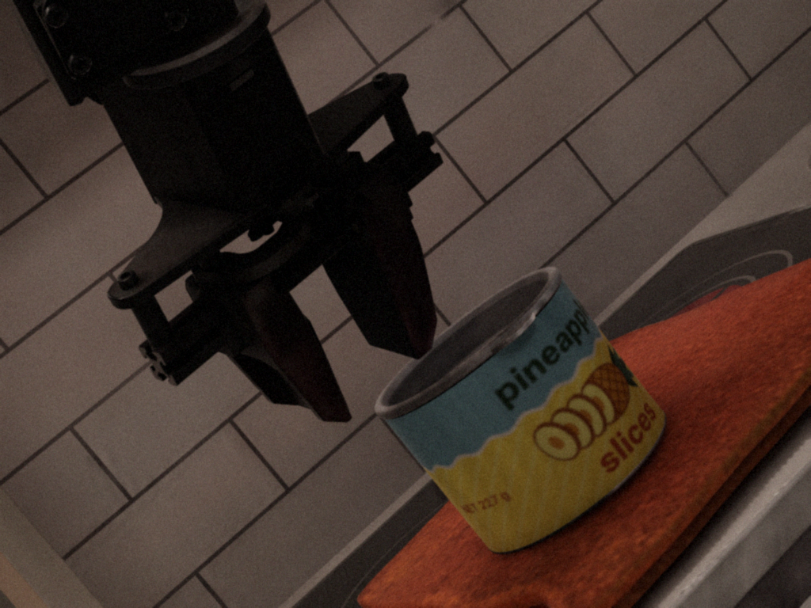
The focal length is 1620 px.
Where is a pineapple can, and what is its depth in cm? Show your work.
Location: (481, 338)
Edges: (375, 410), (562, 274)
Size in pixels = sqrt((562 - 375)^2 + (410 - 274)^2) = 231 px
Actual size ≈ 6.5 cm
Distance = focal length * actual size / size in pixels = 1620 * 6.5 / 231 = 45.6 cm
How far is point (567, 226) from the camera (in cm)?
71.5
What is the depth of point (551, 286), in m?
0.438
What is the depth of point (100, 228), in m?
0.640
